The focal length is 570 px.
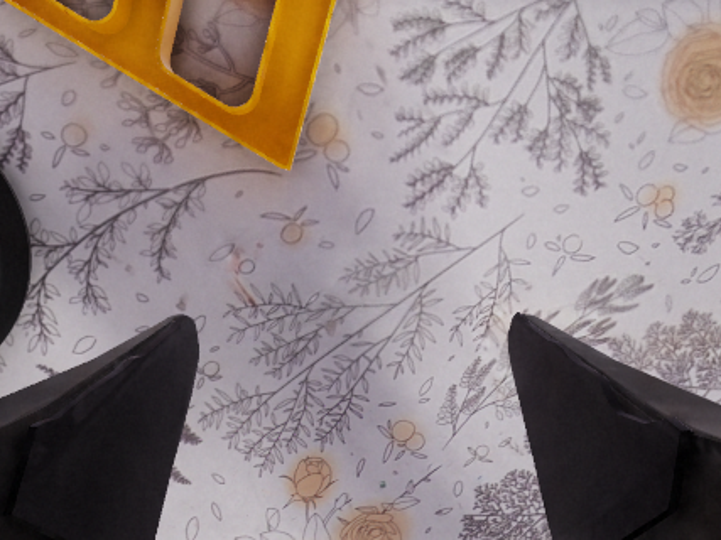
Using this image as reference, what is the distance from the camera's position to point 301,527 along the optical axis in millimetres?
250

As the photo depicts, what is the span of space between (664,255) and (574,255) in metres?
0.039

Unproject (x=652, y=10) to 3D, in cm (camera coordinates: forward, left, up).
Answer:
(22.9, -11.5, 10.2)

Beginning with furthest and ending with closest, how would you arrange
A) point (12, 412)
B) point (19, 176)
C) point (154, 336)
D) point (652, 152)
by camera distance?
point (652, 152) > point (19, 176) > point (154, 336) > point (12, 412)

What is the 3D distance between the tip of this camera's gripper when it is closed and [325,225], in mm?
91

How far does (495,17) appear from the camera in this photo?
22.3 centimetres

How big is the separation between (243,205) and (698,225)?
0.190 m

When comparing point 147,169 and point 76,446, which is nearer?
point 76,446

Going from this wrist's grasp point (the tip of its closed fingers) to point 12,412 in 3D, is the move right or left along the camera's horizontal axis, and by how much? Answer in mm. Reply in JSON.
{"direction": "left", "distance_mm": 48}

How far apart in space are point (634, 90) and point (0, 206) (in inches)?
9.75

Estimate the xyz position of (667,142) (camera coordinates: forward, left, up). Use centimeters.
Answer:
(23.9, -12.6, 5.2)

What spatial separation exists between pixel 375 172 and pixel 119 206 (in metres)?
0.101

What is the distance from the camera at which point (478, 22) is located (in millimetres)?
223

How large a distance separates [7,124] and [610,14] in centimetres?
23.5

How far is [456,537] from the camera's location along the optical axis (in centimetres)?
25.9

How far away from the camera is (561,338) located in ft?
0.407

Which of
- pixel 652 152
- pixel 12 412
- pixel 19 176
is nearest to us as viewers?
pixel 12 412

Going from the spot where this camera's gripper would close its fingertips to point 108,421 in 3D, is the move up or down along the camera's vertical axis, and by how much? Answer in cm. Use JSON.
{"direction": "down", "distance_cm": 1.7}

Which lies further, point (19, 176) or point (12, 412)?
point (19, 176)

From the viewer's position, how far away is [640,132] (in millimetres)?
237

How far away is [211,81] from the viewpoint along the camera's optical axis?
0.216 m

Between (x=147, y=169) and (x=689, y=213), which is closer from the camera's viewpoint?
(x=147, y=169)

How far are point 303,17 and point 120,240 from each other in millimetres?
110

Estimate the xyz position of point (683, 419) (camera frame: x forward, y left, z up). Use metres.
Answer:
(0.082, -0.045, -0.021)

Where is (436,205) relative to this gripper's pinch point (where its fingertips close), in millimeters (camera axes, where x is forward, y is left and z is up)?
(90, -33, 36)

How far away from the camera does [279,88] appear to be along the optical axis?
0.712ft

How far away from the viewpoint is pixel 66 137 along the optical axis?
0.701 feet
